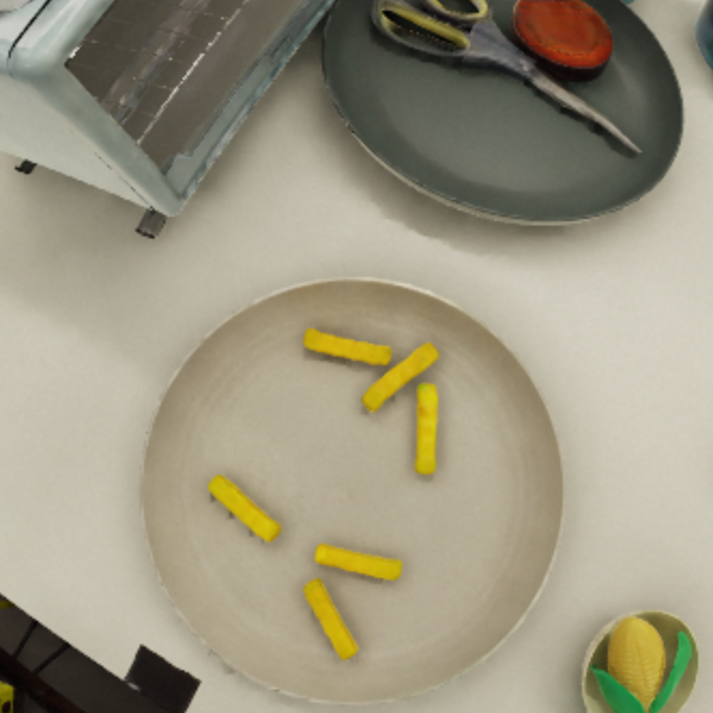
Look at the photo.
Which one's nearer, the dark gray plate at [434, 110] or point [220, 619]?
point [220, 619]
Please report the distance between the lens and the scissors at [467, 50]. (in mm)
around 393 millimeters
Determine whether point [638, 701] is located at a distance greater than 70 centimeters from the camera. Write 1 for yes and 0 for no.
0
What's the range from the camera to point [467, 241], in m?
around 0.388 meters
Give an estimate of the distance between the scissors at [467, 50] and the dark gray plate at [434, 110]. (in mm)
around 54 millimeters
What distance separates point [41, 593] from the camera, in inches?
around 14.1 inches
